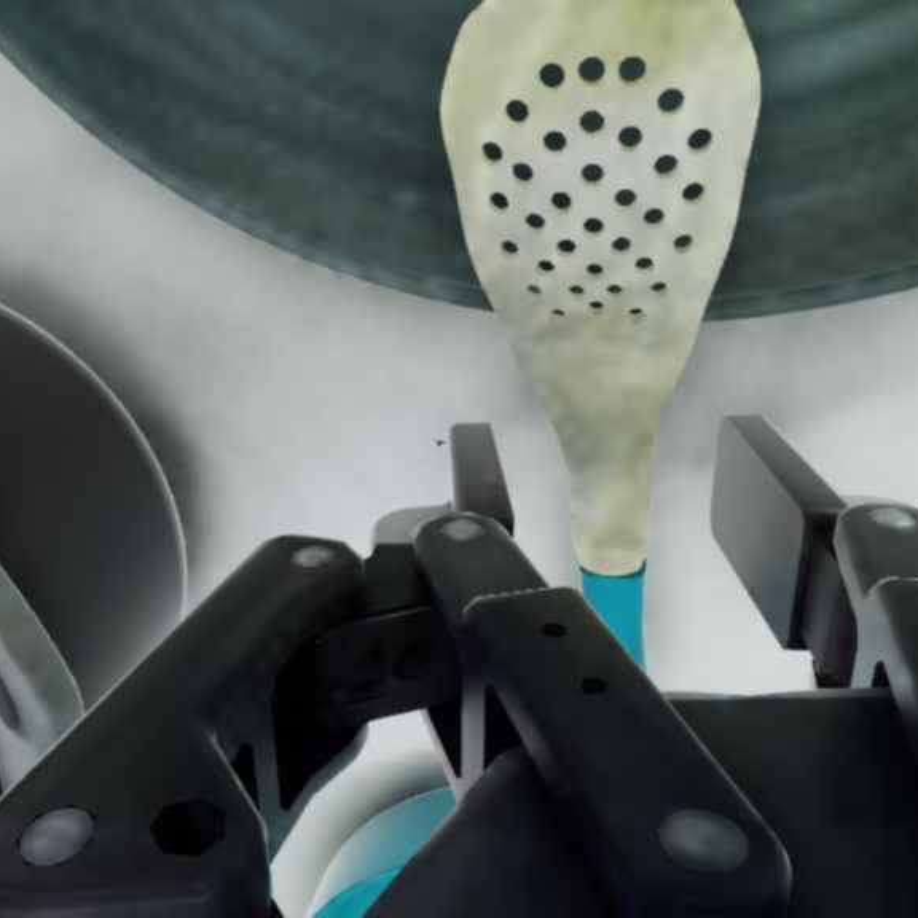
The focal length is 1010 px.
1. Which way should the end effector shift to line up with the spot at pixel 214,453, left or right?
left
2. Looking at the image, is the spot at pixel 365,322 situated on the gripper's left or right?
left
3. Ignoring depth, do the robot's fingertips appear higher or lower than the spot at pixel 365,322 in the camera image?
lower
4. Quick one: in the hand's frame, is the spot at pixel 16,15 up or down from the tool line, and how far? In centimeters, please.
7 cm up
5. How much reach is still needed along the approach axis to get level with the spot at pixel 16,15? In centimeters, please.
1 cm
